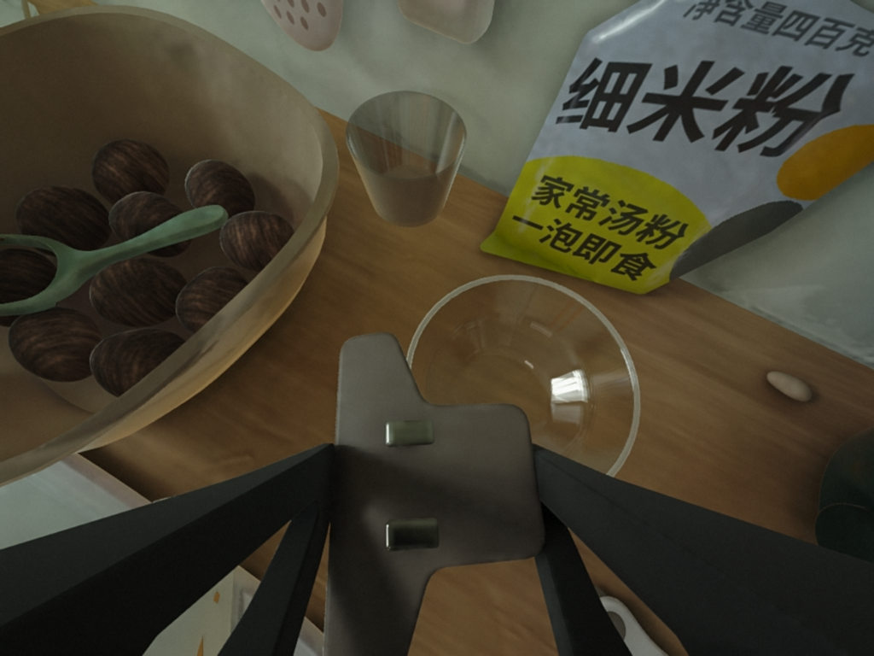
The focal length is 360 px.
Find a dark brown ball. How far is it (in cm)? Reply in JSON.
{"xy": [67, 358], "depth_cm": 20.3}
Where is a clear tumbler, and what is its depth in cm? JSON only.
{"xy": [417, 172], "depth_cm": 30.0}
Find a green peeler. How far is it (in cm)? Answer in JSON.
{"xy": [70, 272], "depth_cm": 21.5}
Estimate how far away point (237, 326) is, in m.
0.18
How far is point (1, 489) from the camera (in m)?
0.19
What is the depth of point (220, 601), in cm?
17.5
